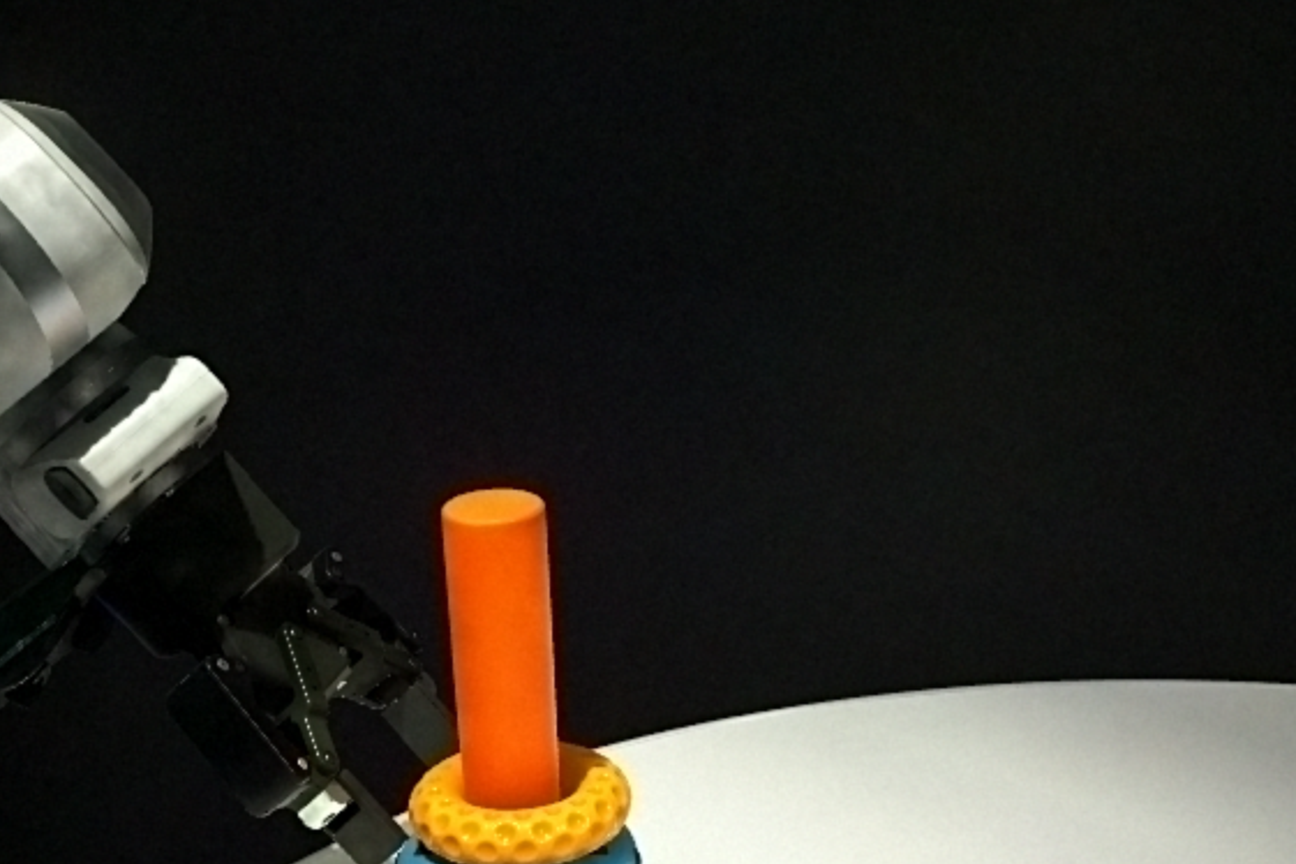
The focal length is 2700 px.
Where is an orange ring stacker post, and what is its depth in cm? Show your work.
Location: (516, 689)
Endpoints: (452, 653), (551, 646)
Size in the image = √((551 - 452)² + (653 - 646)²) = 99 px
True size ≈ 3.9 cm
Depth = focal length · true size / size in the image = 2700 · 3.9 / 99 = 106.4 cm
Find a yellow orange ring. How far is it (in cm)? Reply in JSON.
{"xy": [437, 793], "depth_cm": 107.7}
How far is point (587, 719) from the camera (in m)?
2.14
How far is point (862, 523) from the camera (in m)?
1.97
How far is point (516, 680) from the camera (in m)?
1.05
